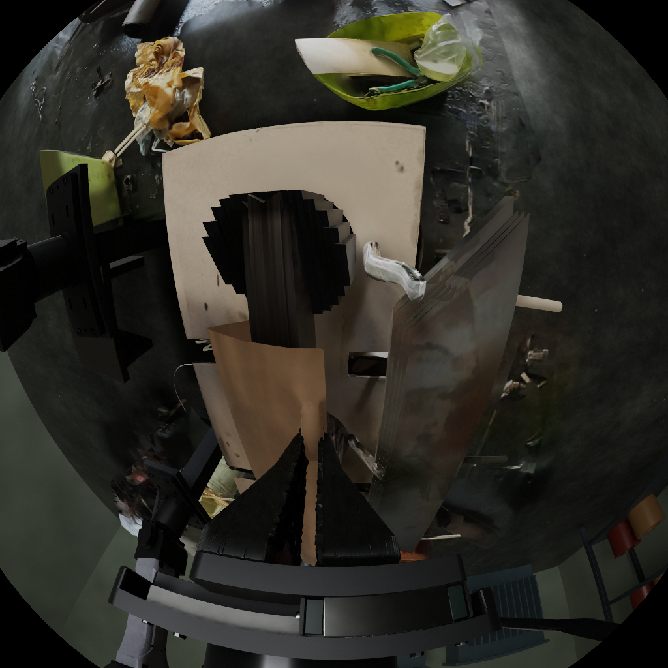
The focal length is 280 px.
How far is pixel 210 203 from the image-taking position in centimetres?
19.8

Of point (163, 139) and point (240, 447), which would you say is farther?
point (163, 139)

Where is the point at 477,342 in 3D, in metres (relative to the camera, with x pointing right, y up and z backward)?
(0.098, -0.006, -0.175)

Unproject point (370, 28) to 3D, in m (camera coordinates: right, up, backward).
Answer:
(0.073, 0.616, -0.320)

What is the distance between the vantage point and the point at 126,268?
64.5 cm

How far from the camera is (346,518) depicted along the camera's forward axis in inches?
2.67

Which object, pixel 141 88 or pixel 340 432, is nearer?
pixel 340 432

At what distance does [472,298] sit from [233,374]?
0.514 feet

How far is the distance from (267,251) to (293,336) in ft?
0.163

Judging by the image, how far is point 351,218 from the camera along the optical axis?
192mm

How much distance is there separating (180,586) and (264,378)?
0.349ft

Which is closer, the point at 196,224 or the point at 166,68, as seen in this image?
the point at 196,224

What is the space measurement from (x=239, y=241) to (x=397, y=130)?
13.4 centimetres

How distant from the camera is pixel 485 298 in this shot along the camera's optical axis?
16.2 centimetres

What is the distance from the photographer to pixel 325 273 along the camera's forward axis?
173 mm

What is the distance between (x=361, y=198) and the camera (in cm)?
18.5

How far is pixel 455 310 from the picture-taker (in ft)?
0.551
